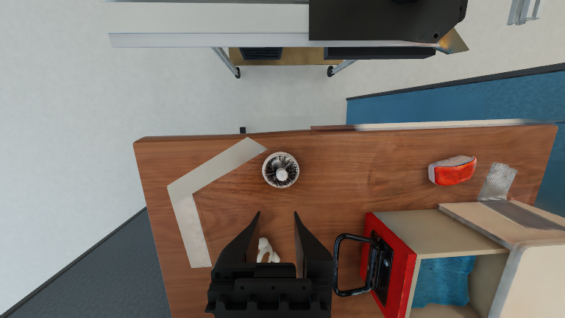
Guess how far the round knobbed disc at (279, 175) is from the lens. Answer in centimetres. Format: JSON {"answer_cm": 21.5}
Guess how far the spot at pixel (356, 132) is from the lens. Answer in centimetres. Format: JSON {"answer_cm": 24.8}
Guess how far the spot at pixel (366, 160) is from the lens. Answer in centimetres. Format: JSON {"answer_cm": 25.8}
